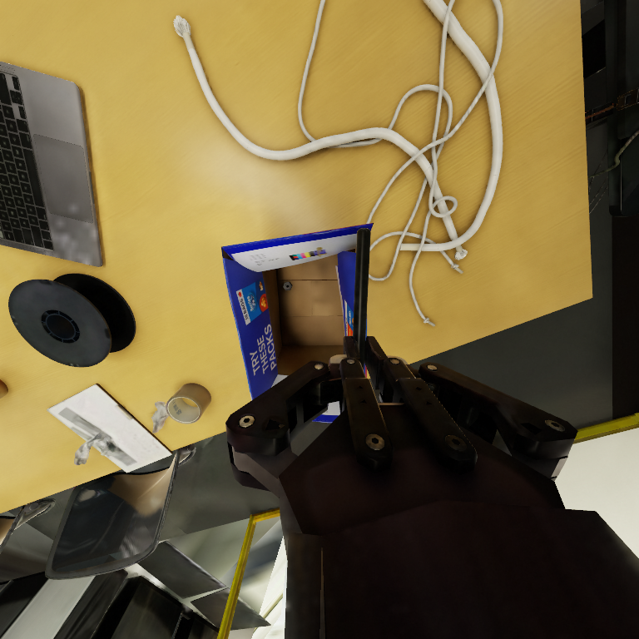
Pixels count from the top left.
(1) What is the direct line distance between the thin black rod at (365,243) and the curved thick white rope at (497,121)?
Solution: Roughly 41.5 cm.
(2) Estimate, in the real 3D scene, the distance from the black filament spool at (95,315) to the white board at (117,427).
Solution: Roughly 40.6 cm.
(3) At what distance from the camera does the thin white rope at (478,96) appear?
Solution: Roughly 34.4 cm.
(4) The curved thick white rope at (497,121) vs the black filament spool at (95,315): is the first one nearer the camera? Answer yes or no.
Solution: Yes.
